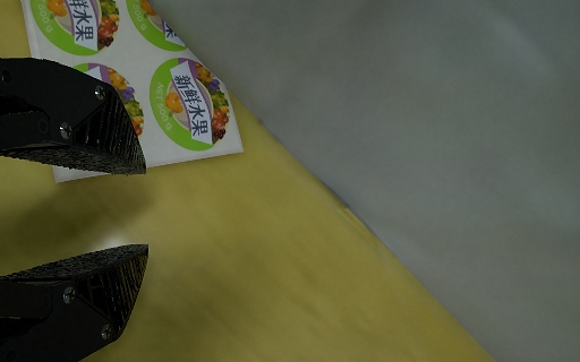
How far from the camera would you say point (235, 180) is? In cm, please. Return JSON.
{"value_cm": 28}
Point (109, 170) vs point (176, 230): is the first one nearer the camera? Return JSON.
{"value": true}
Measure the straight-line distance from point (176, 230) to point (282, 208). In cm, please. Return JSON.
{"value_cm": 7}
